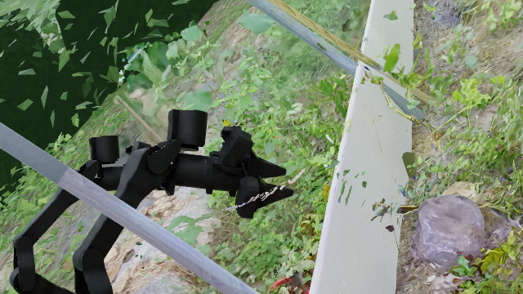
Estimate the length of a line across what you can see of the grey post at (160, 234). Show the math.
Physical span ≈ 3.0 cm
Edges: (153, 246), (165, 228)
Span in pixels = √((165 − 153)² + (246 − 228)²) = 22 px
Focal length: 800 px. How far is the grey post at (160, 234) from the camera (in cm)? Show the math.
Distance = focal length × physical span ÷ span in pixels = 800 × 3.0 ÷ 22 = 109.1 cm
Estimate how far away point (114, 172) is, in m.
1.86
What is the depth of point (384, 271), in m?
1.50
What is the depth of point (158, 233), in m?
1.18
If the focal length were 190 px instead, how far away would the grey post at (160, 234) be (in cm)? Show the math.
Distance = focal length × physical span ÷ span in pixels = 190 × 3.0 ÷ 22 = 25.9 cm
